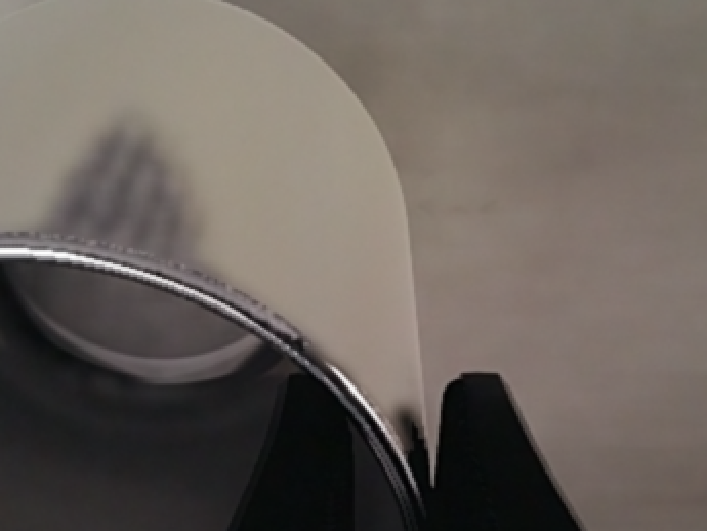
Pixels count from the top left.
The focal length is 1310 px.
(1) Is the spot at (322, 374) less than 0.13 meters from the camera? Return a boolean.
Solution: True
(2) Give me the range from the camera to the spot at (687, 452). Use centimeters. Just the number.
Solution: 25.0
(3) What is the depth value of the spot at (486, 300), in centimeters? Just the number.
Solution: 23.4
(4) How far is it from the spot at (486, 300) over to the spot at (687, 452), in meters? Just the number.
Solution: 0.052
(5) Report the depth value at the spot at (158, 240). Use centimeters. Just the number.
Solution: 9.8
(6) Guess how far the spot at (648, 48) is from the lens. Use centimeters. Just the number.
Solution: 21.4
